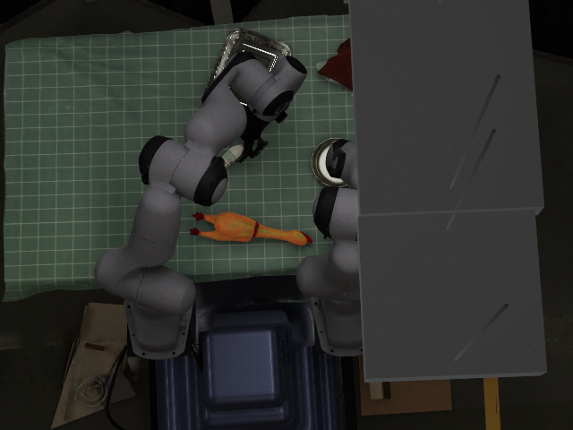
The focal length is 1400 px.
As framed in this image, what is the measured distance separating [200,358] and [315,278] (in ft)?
1.992

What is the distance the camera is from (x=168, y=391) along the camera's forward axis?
13.283 feet

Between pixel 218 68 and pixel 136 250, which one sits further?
pixel 218 68

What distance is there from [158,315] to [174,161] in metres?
0.551

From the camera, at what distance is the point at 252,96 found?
3.521m

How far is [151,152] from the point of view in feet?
10.633

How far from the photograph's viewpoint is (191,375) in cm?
407.6

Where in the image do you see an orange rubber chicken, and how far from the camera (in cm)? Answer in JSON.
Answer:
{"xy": [228, 220], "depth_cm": 373.4}

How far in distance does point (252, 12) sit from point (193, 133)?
1.318 m

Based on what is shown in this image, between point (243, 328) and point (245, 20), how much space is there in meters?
1.183

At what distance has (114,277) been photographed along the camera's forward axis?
3374mm

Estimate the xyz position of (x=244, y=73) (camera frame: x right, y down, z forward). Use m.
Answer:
(-0.104, -0.356, 3.508)

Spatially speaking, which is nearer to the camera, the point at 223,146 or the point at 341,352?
the point at 223,146

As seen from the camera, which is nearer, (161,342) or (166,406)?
(161,342)

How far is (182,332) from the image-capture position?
12.226 feet

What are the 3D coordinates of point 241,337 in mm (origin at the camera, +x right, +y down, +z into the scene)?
(-120, 324, 3711)

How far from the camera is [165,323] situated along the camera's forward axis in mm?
3642

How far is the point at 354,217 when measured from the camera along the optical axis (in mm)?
3080
